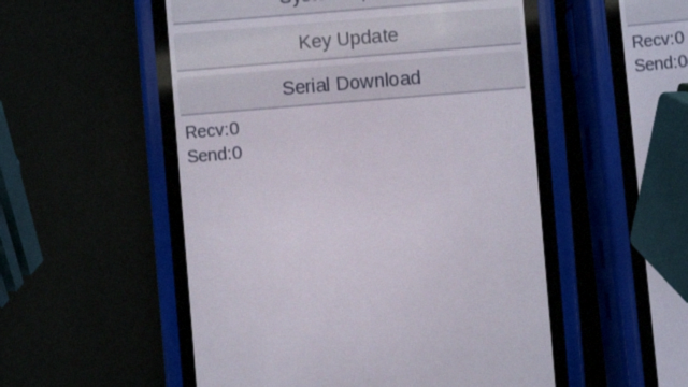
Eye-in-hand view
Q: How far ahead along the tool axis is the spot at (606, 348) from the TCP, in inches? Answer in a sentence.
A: The axial distance from the jaws to the spot at (606, 348) is 0.9 inches.
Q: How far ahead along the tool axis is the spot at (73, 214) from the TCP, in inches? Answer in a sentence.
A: The axial distance from the jaws to the spot at (73, 214) is 2.3 inches.
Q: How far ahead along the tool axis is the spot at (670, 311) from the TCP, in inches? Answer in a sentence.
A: The axial distance from the jaws to the spot at (670, 311) is 0.8 inches.
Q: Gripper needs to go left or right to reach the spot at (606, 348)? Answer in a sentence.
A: Relative to my fingers, the spot at (606, 348) is on my right.
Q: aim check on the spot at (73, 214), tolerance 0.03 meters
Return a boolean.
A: false
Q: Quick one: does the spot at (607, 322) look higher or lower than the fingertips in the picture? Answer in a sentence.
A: The spot at (607, 322) is lower in the picture.
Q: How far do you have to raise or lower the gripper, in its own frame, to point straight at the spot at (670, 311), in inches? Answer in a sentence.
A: In the gripper frame, the vertical correction needed to align with the spot at (670, 311) is 1.4 inches down.
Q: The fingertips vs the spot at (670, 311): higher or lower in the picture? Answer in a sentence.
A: The fingertips are higher in the picture.
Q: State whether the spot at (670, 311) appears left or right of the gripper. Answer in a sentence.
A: Aligning the TCP with the spot at (670, 311) requires a shift to the right.
